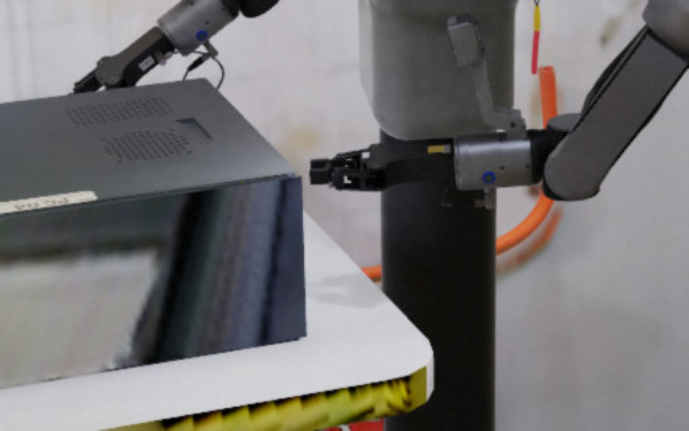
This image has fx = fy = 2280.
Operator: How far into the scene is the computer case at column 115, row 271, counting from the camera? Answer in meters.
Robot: 2.21
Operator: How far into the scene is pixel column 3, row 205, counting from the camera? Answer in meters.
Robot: 2.19
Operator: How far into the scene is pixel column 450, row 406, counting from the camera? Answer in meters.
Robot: 2.57
